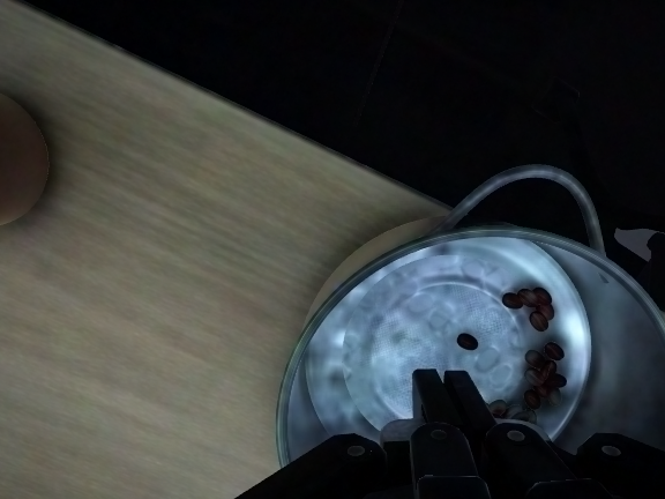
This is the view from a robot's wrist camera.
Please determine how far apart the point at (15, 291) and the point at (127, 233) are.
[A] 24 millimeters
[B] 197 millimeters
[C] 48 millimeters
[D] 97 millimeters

[C]

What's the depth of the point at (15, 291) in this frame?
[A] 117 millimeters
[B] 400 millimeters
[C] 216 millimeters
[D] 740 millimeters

[C]

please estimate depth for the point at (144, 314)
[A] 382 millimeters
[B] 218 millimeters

[B]

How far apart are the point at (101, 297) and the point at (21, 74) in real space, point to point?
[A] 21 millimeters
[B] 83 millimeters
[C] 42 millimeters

[B]

